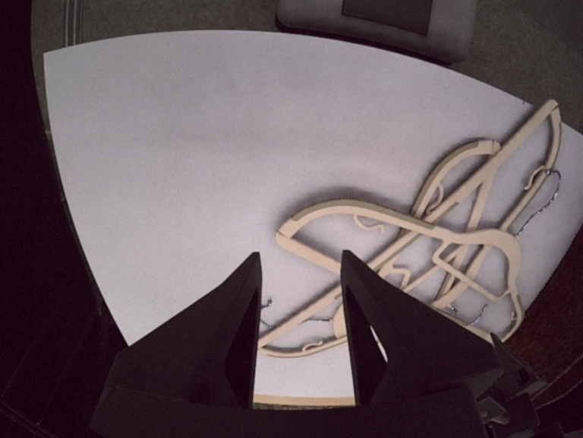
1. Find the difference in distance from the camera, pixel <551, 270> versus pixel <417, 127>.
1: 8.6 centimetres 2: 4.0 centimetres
1
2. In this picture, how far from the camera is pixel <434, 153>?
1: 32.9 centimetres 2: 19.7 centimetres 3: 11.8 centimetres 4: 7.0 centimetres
2
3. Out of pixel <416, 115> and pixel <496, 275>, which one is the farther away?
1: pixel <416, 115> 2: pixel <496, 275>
2
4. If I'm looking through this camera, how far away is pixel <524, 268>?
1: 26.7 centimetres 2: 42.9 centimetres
1
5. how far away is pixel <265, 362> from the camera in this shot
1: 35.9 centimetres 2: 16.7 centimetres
1
